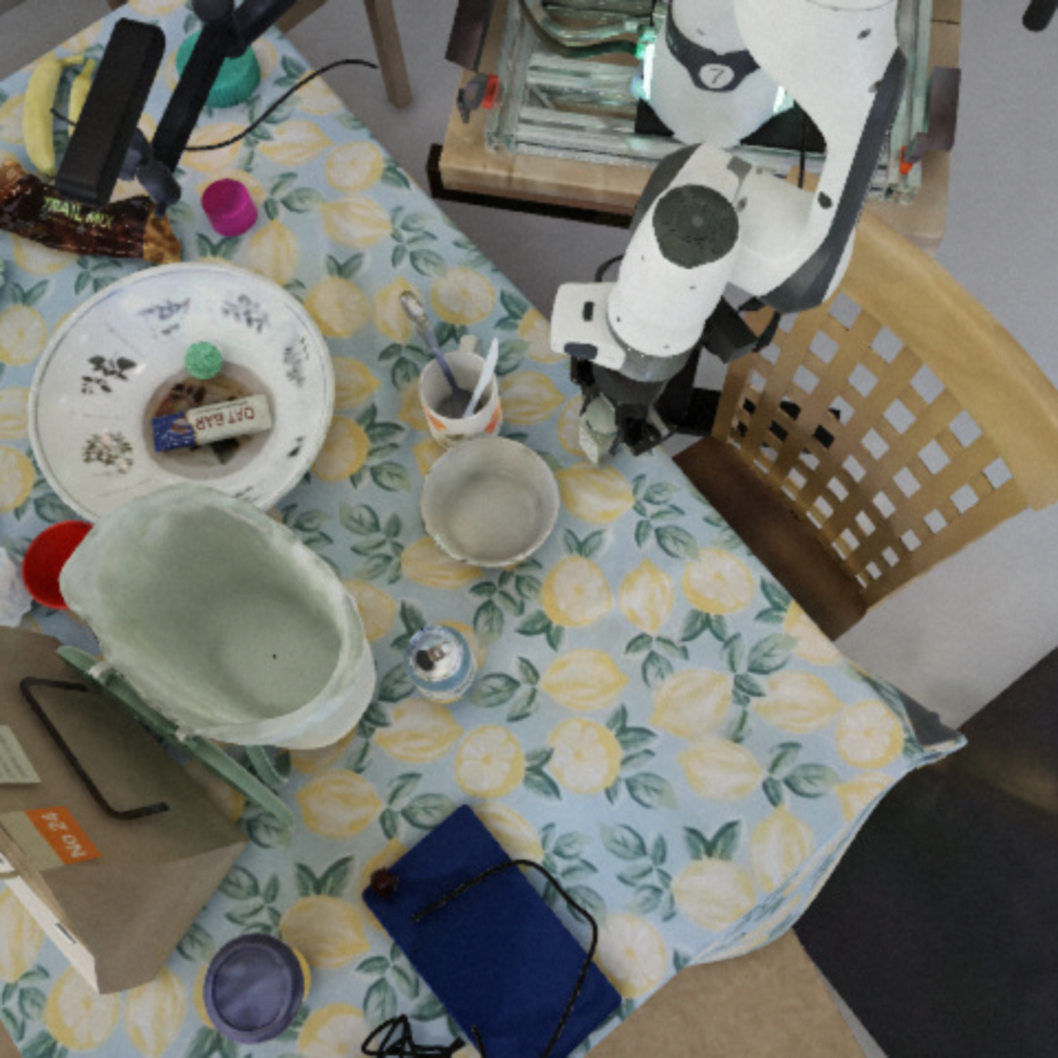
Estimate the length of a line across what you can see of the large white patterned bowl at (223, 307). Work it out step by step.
Physical span ≈ 33.6 cm
Edge pixels: (28, 401), (334, 377)
Span in the image = √((334 - 28)² + (401 - 377)²) = 307 px
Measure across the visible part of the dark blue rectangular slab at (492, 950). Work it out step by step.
Physical span ≈ 22.3 cm
Edge pixels: (413, 846), (555, 1032)
Span in the image = √((555 - 413)² + (1032 - 846)²) = 234 px
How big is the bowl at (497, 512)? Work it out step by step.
Physical span ≈ 14.8 cm
Edge pixels: (420, 501), (559, 501)
Span in the image = 559 - 420 = 139 px
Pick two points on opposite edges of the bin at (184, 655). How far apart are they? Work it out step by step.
Physical span ≈ 19.2 cm
Edge pixels: (138, 694), (297, 535)
Span in the image = √((297 - 138)² + (694 - 535)²) = 225 px
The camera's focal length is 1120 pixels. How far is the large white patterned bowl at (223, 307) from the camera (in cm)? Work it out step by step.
Distance = focal length × physical span / span in the image = 1120 × 33.6 / 307 = 122.6 cm
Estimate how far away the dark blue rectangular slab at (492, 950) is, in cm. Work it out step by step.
Distance = focal length × physical span / span in the image = 1120 × 22.3 / 234 = 106.7 cm
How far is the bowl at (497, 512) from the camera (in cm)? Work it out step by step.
Distance = focal length × physical span / span in the image = 1120 × 14.8 / 139 = 119.3 cm
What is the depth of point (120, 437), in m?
1.257
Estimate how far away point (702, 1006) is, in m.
1.364
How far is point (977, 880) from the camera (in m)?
1.825
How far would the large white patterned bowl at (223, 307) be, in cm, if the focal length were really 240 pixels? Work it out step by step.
Distance = focal length × physical span / span in the image = 240 × 33.6 / 307 = 26.3 cm
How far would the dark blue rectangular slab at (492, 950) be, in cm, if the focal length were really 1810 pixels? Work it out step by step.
Distance = focal length × physical span / span in the image = 1810 × 22.3 / 234 = 172.5 cm
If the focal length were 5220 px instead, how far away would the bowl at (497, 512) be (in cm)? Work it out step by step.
Distance = focal length × physical span / span in the image = 5220 × 14.8 / 139 = 555.8 cm
